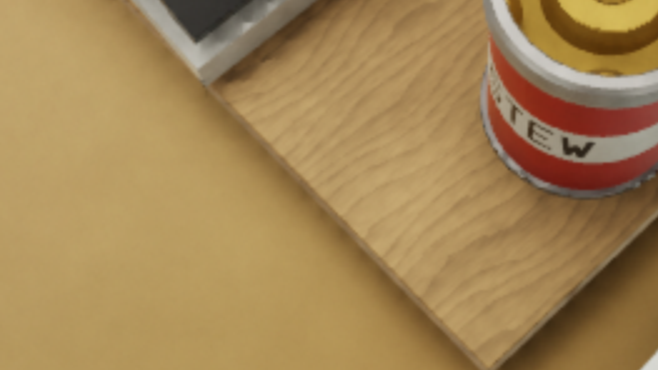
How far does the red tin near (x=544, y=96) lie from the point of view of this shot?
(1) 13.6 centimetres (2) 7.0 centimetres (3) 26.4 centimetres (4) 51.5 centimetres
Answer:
(3) 26.4 centimetres
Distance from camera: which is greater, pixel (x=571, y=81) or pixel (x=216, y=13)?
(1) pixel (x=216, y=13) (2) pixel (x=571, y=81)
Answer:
(1) pixel (x=216, y=13)
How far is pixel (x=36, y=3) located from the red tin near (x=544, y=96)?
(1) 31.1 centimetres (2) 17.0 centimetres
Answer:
(2) 17.0 centimetres
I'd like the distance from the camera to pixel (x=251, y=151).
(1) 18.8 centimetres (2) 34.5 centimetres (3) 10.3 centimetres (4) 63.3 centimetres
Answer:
(2) 34.5 centimetres
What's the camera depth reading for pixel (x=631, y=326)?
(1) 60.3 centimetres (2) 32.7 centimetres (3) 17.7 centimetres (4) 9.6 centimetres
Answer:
(2) 32.7 centimetres
